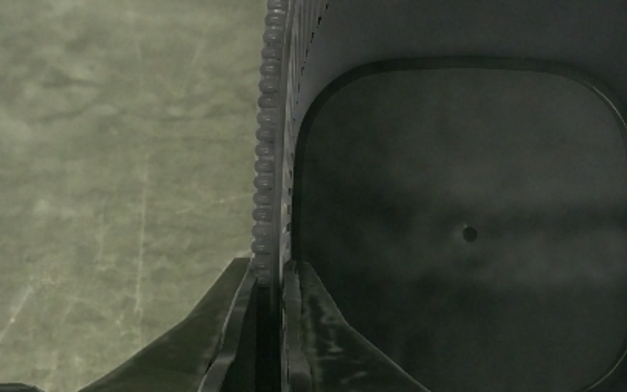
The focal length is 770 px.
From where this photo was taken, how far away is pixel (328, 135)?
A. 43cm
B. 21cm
A.

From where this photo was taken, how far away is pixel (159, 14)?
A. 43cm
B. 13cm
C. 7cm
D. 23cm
A.

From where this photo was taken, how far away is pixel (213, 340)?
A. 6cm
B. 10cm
B.

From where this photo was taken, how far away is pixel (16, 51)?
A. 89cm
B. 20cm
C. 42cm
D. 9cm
C.

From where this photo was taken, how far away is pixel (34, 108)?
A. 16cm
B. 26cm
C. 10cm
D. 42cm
D.

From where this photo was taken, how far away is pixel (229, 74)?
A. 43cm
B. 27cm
A.

